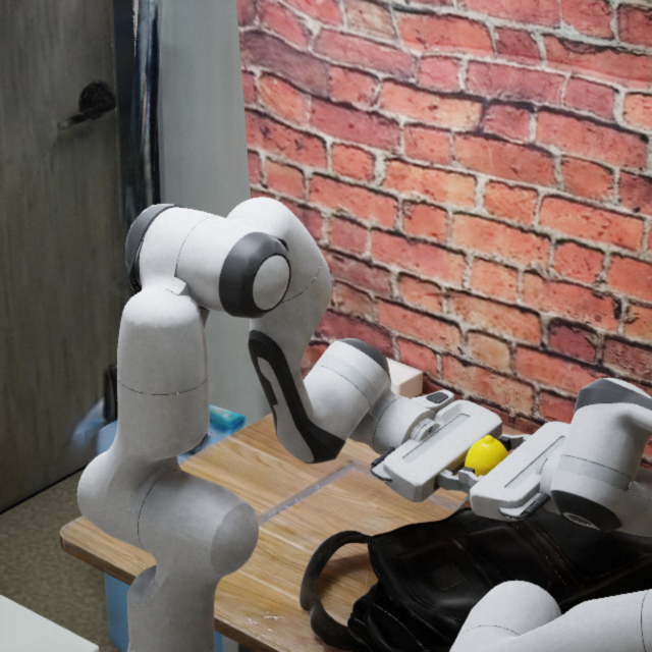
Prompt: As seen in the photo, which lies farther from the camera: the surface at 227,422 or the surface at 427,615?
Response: The surface at 227,422

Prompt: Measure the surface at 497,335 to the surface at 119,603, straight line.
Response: About 1.28 m

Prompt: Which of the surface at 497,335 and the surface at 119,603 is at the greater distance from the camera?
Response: The surface at 119,603

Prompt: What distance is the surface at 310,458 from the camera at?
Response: About 2.60 m

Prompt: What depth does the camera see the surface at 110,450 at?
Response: About 2.38 m

